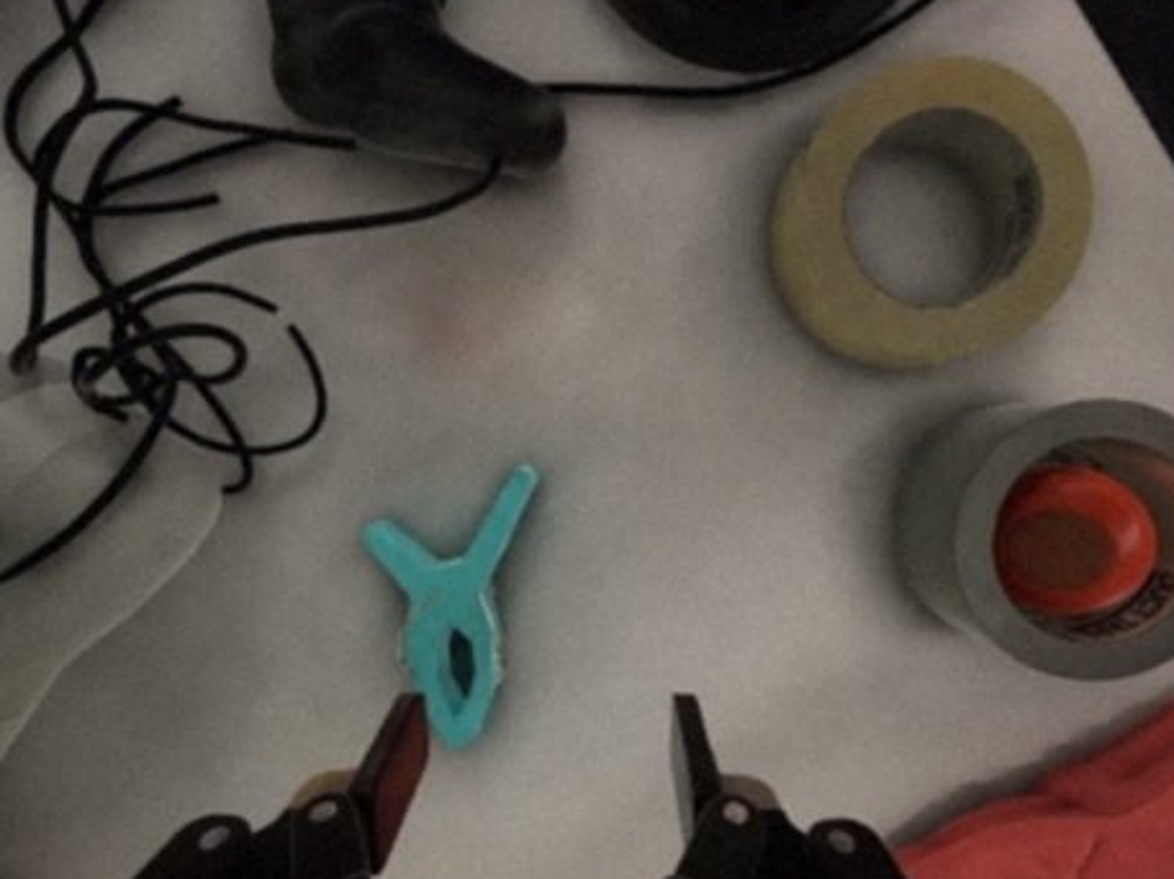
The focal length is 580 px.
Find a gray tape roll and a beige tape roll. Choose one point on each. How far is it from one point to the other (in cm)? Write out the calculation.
Gray tape roll: pixel (969, 474), depth ≈ 20.9 cm
Beige tape roll: pixel (913, 109), depth ≈ 21.9 cm
Offset in the image plane ≈ 13.9 cm
Depth offset = 21.9 − 20.9 = 1.0 cm
Distance = √(offset in the image plane² + depth offset²) = √(13.9² + 1.0²) = 13.9 cm
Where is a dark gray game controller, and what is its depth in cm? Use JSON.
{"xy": [345, 52], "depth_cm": 19.4}
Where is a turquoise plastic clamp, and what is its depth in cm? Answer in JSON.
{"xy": [435, 592], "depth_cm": 24.0}
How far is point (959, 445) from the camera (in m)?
0.23
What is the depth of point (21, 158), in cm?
23.7
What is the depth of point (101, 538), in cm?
19.6
